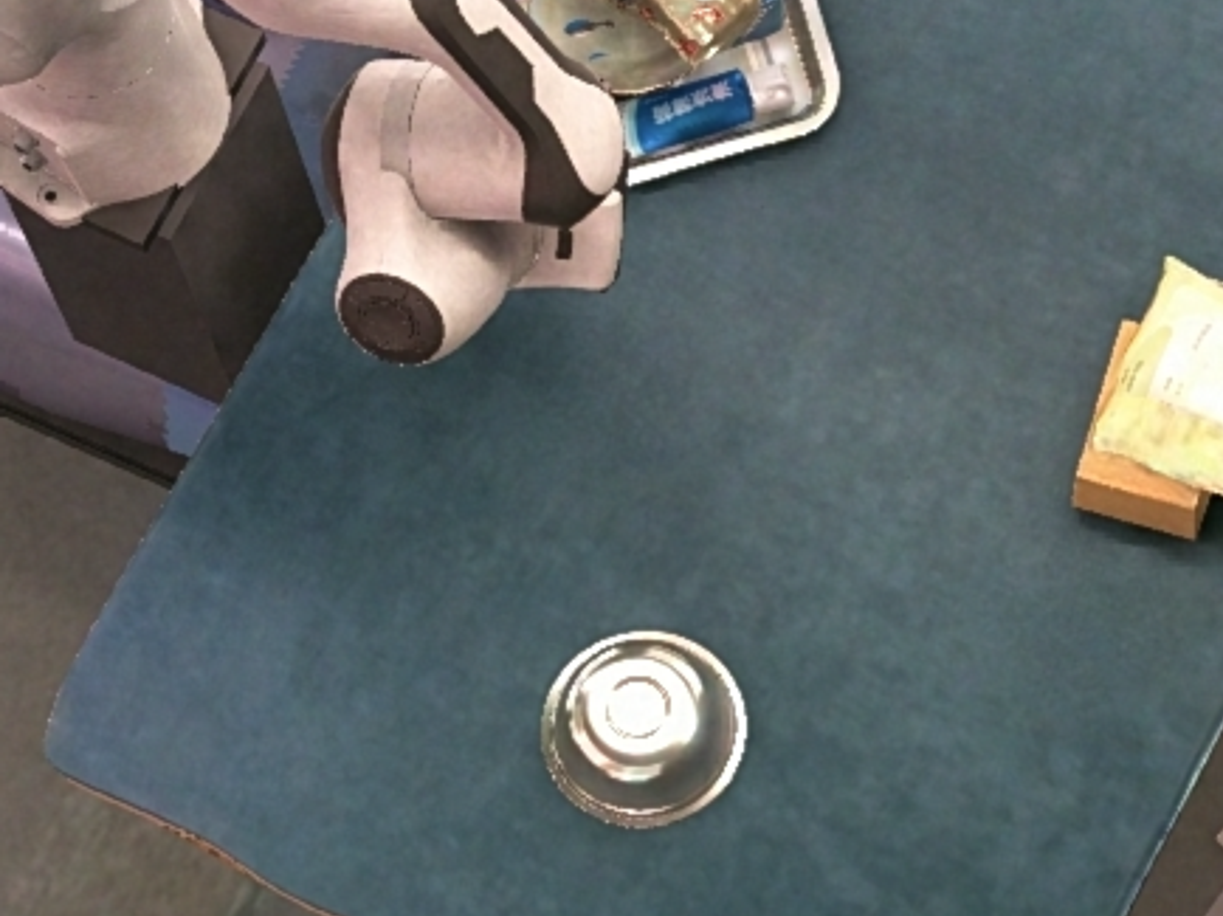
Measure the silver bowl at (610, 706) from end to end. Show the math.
True size ≈ 13.1 cm
Opposite edges: (572, 800), (715, 656)
Apparent size = √((715 - 572)² + (800 - 656)²) = 203 px
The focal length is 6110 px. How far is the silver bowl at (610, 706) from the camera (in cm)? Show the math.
Depth = focal length × true size / apparent size = 6110 × 13.1 / 203 = 394.3 cm
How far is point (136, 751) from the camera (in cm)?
392.6
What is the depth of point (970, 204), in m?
4.041
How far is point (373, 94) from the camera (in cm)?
371.4
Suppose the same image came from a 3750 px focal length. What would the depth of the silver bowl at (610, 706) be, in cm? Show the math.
Depth = focal length × true size / apparent size = 3750 × 13.1 / 203 = 242.0 cm
